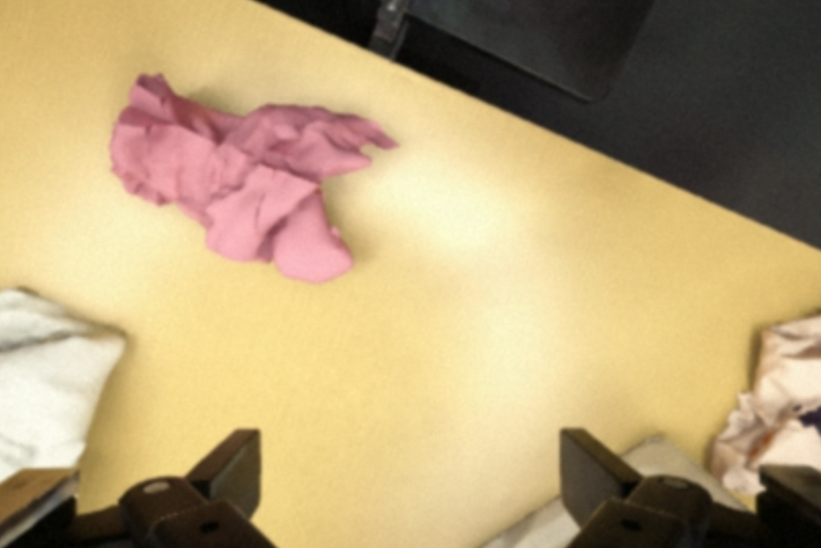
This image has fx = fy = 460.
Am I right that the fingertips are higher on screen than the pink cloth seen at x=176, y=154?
No

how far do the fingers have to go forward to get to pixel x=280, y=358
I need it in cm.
26.1 cm

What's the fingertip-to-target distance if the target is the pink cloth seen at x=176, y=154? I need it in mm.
266 mm

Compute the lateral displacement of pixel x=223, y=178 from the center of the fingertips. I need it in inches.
Left by 4.9 in

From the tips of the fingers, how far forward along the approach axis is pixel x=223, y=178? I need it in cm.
16.7 cm

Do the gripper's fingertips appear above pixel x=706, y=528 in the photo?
Yes

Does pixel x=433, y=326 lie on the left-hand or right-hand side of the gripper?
Right

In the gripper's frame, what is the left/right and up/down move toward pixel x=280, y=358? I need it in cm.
Left by 10.8 cm and down by 1.8 cm

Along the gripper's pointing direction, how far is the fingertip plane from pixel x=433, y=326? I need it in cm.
26.4 cm

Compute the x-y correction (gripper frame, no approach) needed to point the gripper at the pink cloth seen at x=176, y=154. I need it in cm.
Left by 15.6 cm and up by 13.8 cm

